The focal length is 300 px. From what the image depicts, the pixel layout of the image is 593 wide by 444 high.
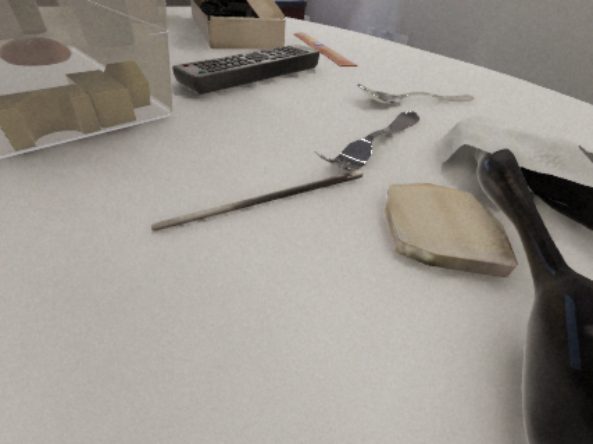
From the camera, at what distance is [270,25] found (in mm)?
482

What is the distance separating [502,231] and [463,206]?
0.027 meters

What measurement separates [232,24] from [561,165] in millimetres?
467

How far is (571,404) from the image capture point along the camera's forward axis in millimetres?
82

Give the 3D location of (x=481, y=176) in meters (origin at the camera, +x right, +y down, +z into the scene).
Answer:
(0.129, -0.032, 0.209)

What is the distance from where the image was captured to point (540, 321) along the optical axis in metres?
0.112

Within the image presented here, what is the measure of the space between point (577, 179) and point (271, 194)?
0.193 metres

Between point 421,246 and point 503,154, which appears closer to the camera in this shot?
point 421,246

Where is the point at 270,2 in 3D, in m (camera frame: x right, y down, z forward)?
(-0.041, -0.343, 0.467)

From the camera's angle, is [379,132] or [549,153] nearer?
[549,153]

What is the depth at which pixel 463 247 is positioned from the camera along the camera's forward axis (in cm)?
16.5

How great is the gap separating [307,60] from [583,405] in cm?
43.2

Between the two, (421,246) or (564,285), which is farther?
(421,246)

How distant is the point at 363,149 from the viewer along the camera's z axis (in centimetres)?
24.8

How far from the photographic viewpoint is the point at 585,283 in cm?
11.1

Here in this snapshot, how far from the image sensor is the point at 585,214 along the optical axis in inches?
7.99

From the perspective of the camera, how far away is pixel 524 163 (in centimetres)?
20.3
